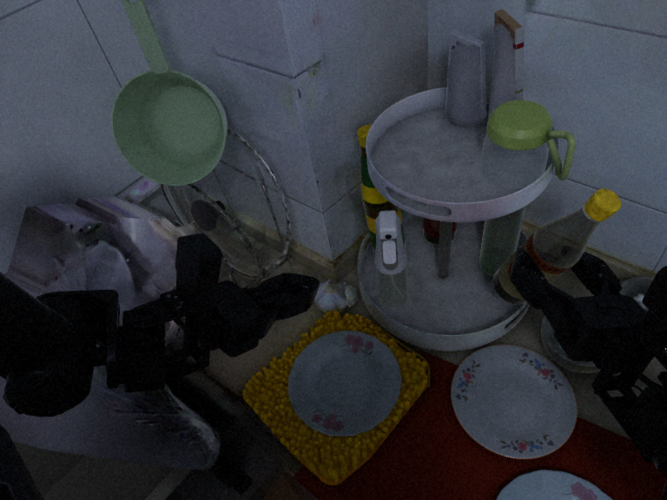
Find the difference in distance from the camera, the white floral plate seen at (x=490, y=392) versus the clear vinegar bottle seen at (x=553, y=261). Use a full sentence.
The range offset of the white floral plate seen at (x=490, y=392) beyond the clear vinegar bottle seen at (x=553, y=261) is 122 millimetres.
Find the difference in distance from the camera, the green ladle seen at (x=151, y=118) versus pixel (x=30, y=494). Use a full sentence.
The range offset of the green ladle seen at (x=151, y=118) beyond pixel (x=30, y=494) is 537 millimetres.
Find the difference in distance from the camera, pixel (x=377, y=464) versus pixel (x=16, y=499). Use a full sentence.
The range offset of pixel (x=377, y=464) beyond pixel (x=16, y=499) is 458 millimetres.
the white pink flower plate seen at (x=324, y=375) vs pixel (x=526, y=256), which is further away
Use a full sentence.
Depth comparison of the white pink flower plate seen at (x=324, y=375) and pixel (x=526, y=256): the farther is the white pink flower plate seen at (x=324, y=375).
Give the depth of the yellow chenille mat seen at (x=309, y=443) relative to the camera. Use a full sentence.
Seen from the camera, the yellow chenille mat seen at (x=309, y=443) lies at a depth of 709 millimetres.
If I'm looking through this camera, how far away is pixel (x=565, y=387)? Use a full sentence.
In camera coordinates, pixel (x=565, y=387) has a depth of 719 millimetres.
